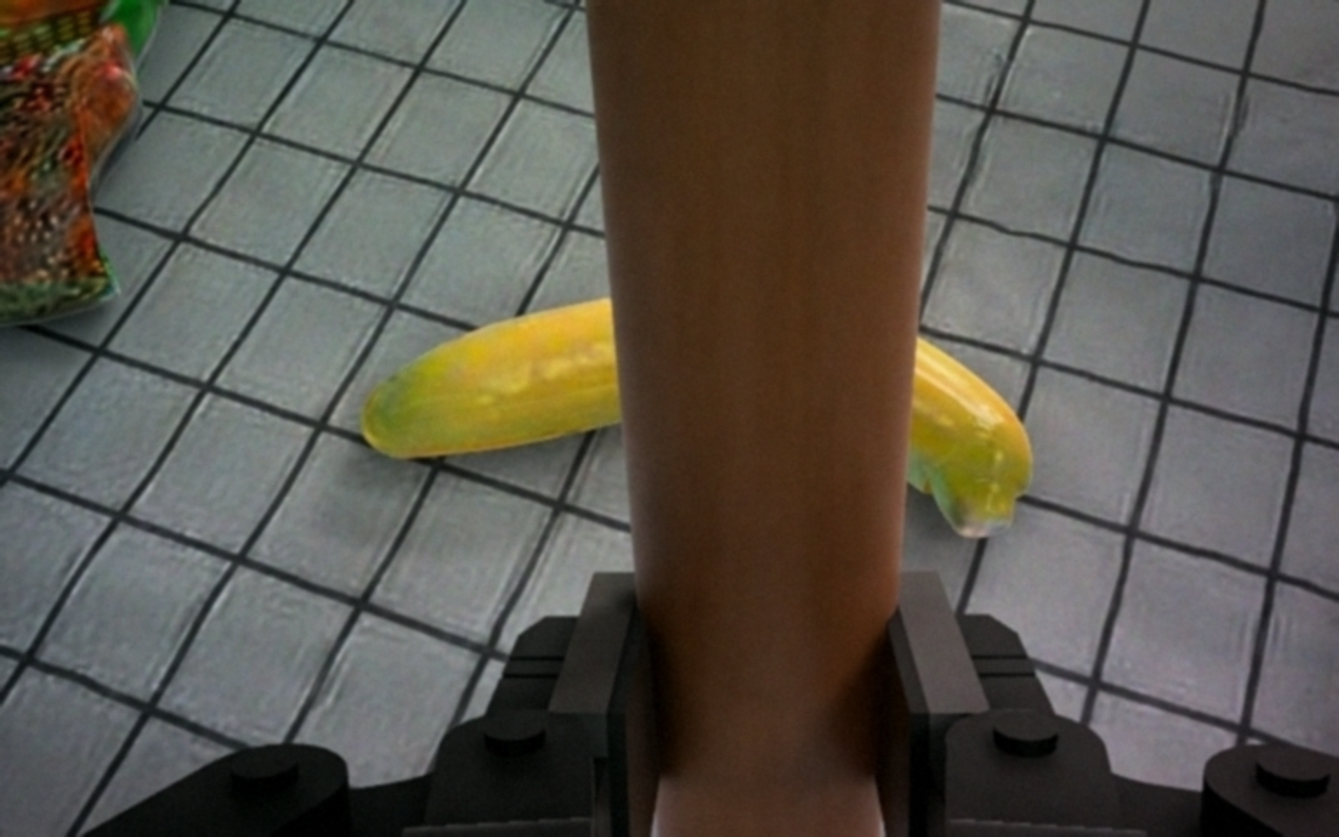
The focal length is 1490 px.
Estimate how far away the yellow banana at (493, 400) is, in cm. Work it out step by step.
Actual size ≈ 3.5 cm
Opposite edges: (478, 329), (503, 448)
Size in pixels = √((503 − 478)² + (448 − 329)²) = 122 px
Distance = focal length × actual size ÷ size in pixels = 1490 × 3.5 ÷ 122 = 42.7 cm
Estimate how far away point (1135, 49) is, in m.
0.51
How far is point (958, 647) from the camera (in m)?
0.13
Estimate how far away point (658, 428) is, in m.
0.12
